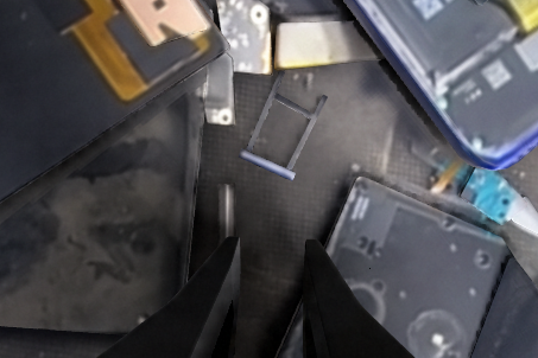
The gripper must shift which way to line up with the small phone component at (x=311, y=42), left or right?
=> right
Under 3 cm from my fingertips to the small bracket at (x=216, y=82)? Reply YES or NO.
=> NO
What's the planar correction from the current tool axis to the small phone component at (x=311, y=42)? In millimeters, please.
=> right by 10 mm / up by 43 mm
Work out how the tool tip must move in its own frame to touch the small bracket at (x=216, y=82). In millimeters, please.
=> left by 15 mm / up by 35 mm / forward by 28 mm
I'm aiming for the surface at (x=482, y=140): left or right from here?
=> right
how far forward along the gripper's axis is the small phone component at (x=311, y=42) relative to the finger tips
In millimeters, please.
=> 35 mm
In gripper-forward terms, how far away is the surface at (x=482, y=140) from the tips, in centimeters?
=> 0.7 cm
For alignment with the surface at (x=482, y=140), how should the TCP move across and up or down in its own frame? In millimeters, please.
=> right by 49 mm / up by 29 mm
